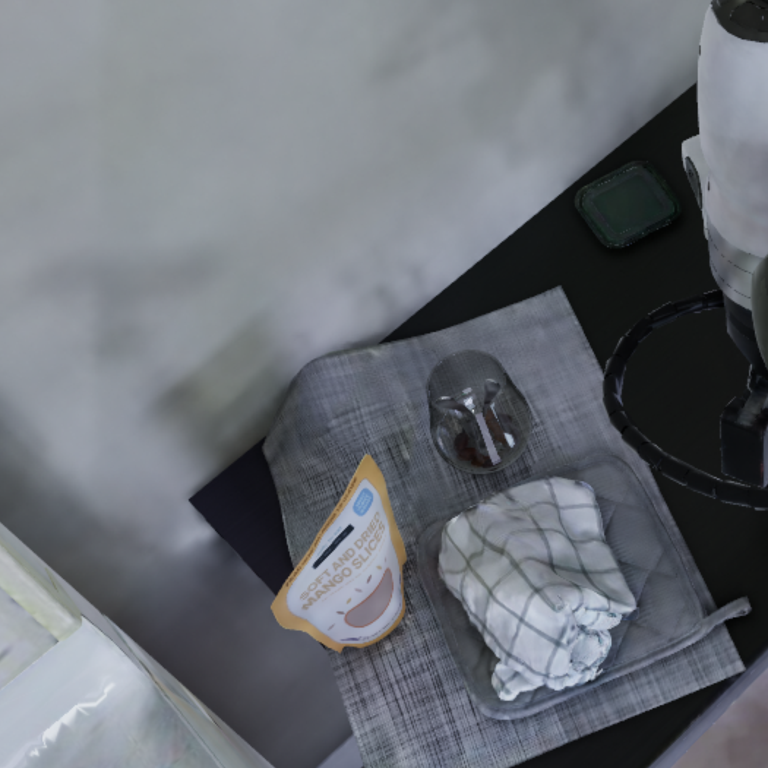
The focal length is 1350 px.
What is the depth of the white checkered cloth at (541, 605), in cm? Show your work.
Actual span: about 18.8 cm
Endpoints: (497, 490), (572, 685)
Span in pixels = sqrt((572 - 497)^2 + (685 - 490)^2) = 209 px
Depth = focal length * actual span / span in pixels = 1350 * 18.8 / 209 = 121.4 cm
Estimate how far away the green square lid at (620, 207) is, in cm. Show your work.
Actual span: about 9.3 cm
Endpoints: (588, 225), (667, 183)
Span in pixels = sqrt((667 - 588)^2 + (225 - 183)^2) = 89 px
Depth = focal length * actual span / span in pixels = 1350 * 9.3 / 89 = 141.1 cm
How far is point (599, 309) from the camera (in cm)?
133.2
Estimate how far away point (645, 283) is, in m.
1.340
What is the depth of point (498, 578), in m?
1.108
